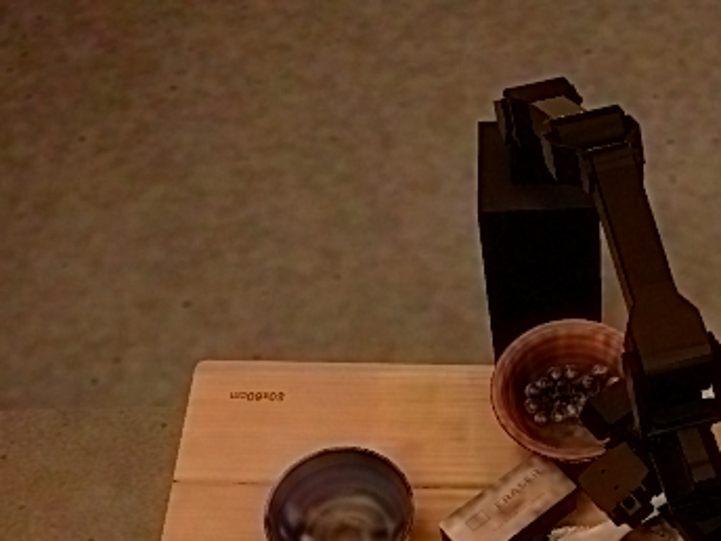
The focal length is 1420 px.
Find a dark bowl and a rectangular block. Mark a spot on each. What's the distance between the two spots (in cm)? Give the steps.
Dark bowl: at (338, 518), depth ≈ 140.8 cm
Rectangular block: at (541, 489), depth ≈ 137.4 cm
Offset in the image plane ≈ 20.3 cm
Depth offset = 140.8 − 137.4 = 3.4 cm
Total distance = √(offset in the image plane² + depth offset²) = √(20.3² + 3.4²) = 20.6 cm
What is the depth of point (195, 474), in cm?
145.0
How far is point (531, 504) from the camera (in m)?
1.37
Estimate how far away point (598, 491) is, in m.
1.27
